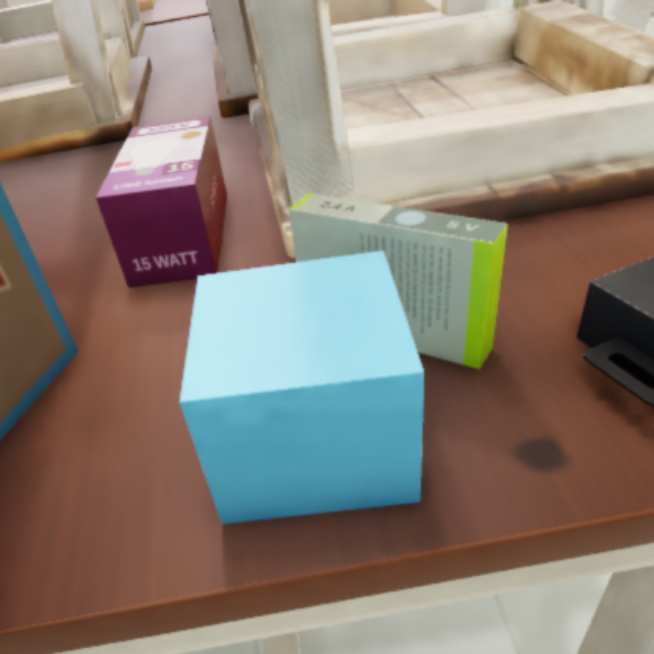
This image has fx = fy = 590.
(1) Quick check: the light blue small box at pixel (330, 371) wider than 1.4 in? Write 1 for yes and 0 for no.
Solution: 1
